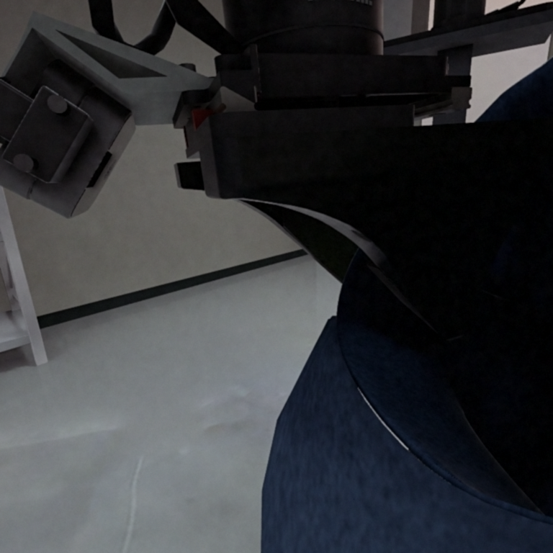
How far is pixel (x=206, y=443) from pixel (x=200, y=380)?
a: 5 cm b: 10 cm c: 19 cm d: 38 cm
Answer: d
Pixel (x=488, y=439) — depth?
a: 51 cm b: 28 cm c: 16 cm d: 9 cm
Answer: c
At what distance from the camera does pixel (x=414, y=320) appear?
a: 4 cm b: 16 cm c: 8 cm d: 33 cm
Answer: b
